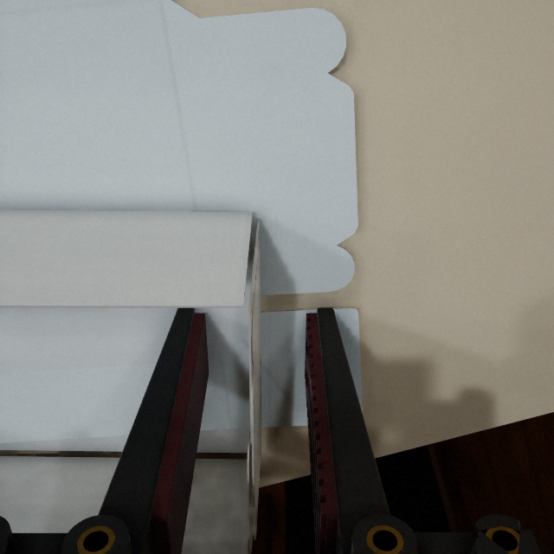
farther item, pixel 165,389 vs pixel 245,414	pixel 245,414
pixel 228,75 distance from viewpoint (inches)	5.7
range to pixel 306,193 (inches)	6.2
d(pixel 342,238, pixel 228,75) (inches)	1.9
